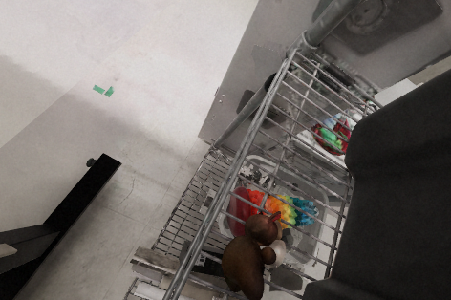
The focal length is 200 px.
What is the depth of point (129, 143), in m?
0.838
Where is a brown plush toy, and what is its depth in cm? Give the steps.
Location: (262, 227)
Opposite edges: (232, 291), (279, 211)
Span in the image = sqrt((279 - 232)**2 + (291 - 211)**2) = 93 px
Real span ~ 8.0 cm
Distance = focal length * real span / span in the image = 200 * 8.0 / 93 = 17.2 cm
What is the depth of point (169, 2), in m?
1.071
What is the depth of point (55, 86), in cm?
79.1
